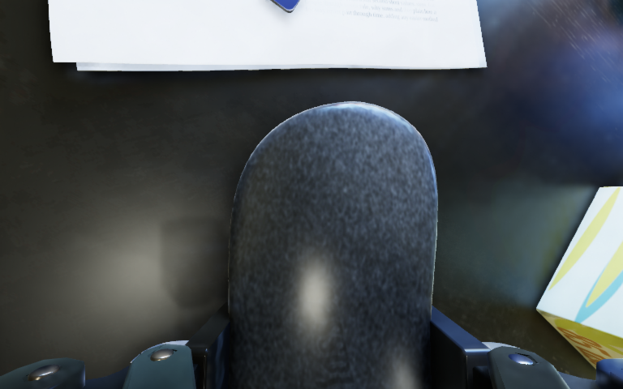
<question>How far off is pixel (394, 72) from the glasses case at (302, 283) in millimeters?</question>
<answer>around 134 mm</answer>
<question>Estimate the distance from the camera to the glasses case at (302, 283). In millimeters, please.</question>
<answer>around 80 mm</answer>
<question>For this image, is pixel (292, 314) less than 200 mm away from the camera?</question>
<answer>yes</answer>
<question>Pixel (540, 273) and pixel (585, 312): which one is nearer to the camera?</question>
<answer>pixel (585, 312)</answer>
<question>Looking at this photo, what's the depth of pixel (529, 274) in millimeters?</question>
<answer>around 178 mm</answer>
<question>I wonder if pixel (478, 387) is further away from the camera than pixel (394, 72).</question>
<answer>no</answer>
